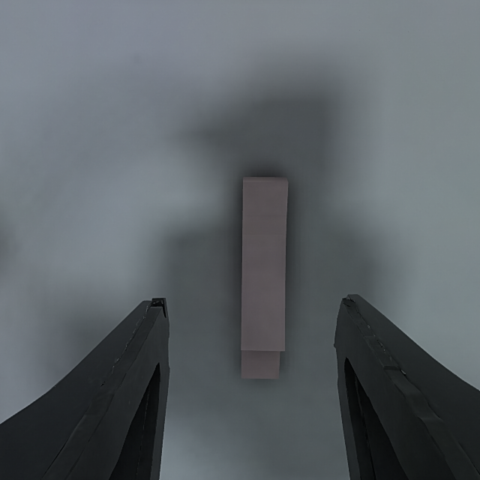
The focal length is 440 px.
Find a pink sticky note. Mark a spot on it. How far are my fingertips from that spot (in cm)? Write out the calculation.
Where the fingertips would meet: pixel (251, 318), depth ≈ 10.0 cm
Pink sticky note: pixel (262, 208), depth ≈ 19.3 cm
Forward = object depth − fingertip depth = 19.3 − 10.0 = 9.3 cm
Right of the fingertips ≈ 0.7 cm
Down from the fingertips ≈ -3.2 cm
Distance = √(forward² + right² + down²) = √(9.3² + 0.7² + (-3.2)²) = 9.9 cm
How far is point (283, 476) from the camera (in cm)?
26.7
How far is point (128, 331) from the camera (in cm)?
8.2
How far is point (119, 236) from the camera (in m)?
0.210
